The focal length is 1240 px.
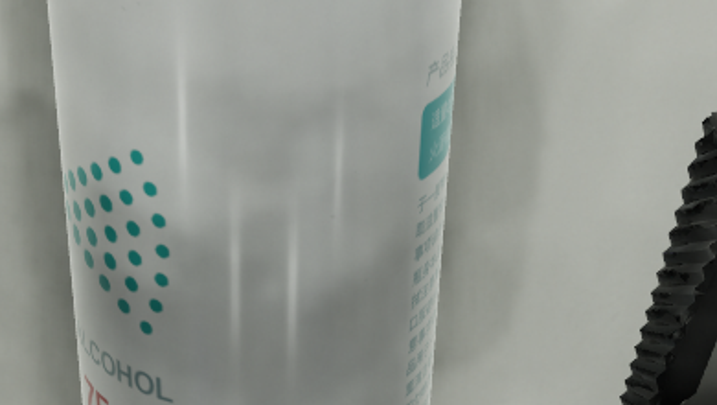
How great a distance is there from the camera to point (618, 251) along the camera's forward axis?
16.5 cm

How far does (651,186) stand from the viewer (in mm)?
161

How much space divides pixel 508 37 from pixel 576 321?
1.65 inches

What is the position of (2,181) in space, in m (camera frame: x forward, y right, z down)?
(0.149, -0.043, -0.003)

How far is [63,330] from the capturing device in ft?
0.52

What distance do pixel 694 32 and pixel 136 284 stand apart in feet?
0.25

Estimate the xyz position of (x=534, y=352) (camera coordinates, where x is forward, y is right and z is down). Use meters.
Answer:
(0.170, 0.024, 0.020)

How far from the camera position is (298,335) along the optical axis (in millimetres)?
117

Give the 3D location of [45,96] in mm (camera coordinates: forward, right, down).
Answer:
(145, -37, -13)

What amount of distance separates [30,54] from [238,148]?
0.153 ft

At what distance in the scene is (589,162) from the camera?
158 mm

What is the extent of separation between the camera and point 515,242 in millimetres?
162

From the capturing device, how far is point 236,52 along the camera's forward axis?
10.4cm

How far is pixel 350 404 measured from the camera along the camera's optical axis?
0.12 m

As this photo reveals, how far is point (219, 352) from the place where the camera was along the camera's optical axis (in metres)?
0.12
